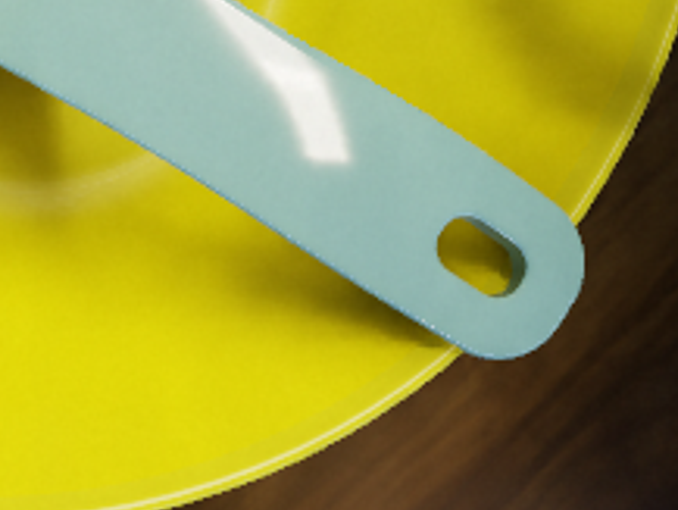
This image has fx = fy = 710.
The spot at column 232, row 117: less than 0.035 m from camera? No
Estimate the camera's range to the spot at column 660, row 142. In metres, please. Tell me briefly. It's 0.202 m away.
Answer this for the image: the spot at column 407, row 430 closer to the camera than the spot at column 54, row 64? No
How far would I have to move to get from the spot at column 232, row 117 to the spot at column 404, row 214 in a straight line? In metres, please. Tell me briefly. Roughly 0.025 m.
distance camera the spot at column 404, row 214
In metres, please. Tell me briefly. Roughly 0.093 m from the viewpoint.
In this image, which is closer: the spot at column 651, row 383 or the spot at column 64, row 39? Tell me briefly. It looks like the spot at column 64, row 39 is nearer.
